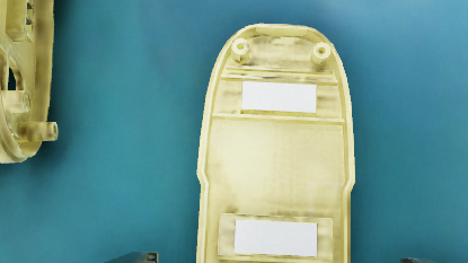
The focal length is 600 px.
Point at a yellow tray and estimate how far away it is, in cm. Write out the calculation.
Pixel: (250, 137)
Opposite edges: (199, 216), (350, 216)
Size in the image = 350 - 199 = 151 px
Real size ≈ 3.0 cm
Depth = focal length · real size / size in the image = 600 · 3.0 / 151 = 11.9 cm
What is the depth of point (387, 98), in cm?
13.1
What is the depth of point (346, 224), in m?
0.117
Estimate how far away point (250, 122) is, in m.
0.127
